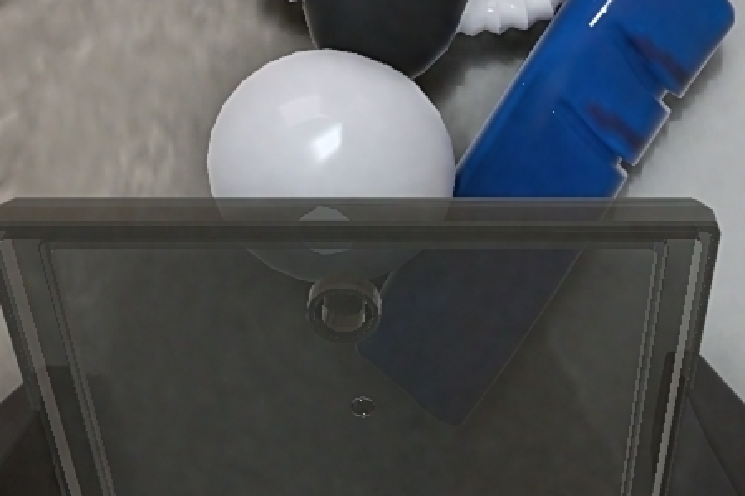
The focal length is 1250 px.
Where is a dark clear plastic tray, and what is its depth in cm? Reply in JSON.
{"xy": [543, 379], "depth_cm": 11.7}
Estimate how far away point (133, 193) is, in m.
0.129
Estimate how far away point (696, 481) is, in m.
0.108
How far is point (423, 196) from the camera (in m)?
0.109
